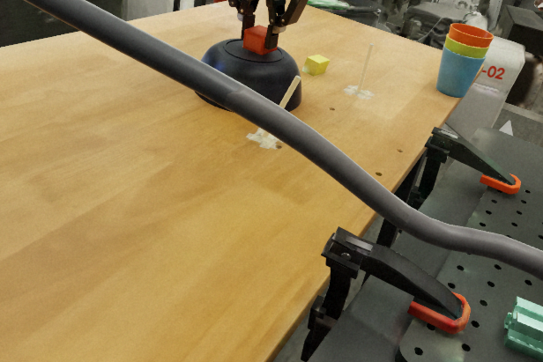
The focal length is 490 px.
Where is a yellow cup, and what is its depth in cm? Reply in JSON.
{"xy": [477, 54], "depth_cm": 86.0}
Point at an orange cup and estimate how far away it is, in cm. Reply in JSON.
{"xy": [457, 33], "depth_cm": 85.8}
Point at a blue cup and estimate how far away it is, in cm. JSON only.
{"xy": [450, 69], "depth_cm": 88.3}
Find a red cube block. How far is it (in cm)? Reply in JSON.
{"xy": [251, 42], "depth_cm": 71.4}
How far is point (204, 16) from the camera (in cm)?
104.7
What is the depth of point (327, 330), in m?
0.392
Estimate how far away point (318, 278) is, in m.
0.441
